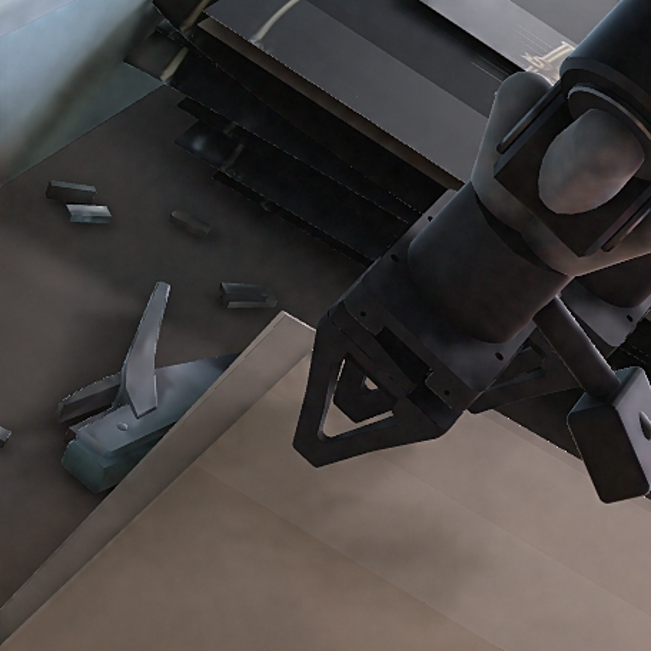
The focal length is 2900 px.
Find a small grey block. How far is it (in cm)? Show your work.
Location: (195, 226)
Edges: (171, 214), (208, 232)
Span in pixels = √((208 - 171)² + (232 - 214)²) = 41 px
Real span ≈ 2.3 cm
Distance = focal length · real span / span in pixels = 2900 · 2.3 / 41 = 162.7 cm
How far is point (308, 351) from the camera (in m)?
1.469
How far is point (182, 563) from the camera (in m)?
1.297
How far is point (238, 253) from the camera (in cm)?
159.0
